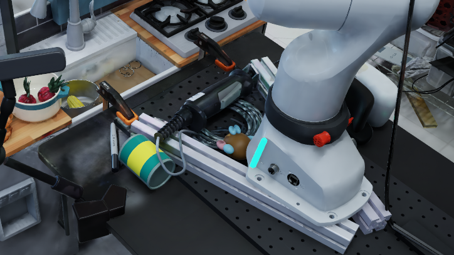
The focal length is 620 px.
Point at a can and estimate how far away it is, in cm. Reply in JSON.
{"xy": [137, 156], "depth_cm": 107.9}
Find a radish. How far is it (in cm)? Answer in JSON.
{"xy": [44, 96], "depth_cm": 140.6}
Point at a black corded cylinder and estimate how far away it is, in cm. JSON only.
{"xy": [208, 104], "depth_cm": 114.8}
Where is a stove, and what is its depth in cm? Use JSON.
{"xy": [168, 13], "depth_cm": 165.5}
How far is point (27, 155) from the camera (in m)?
1.392
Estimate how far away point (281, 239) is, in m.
1.043
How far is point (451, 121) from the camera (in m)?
2.315
